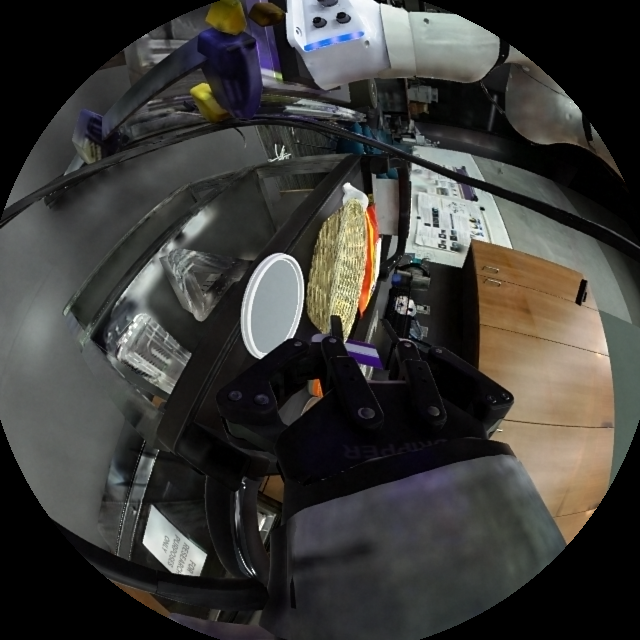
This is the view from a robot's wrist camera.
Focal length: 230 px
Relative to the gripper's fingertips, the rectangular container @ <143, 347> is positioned 33.7cm to the left, 9.9cm down and 11.6cm forward.
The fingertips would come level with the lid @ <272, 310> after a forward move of 7.4cm.
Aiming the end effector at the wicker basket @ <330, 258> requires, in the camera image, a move up.
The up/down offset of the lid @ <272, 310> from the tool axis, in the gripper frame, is 1.6cm down.
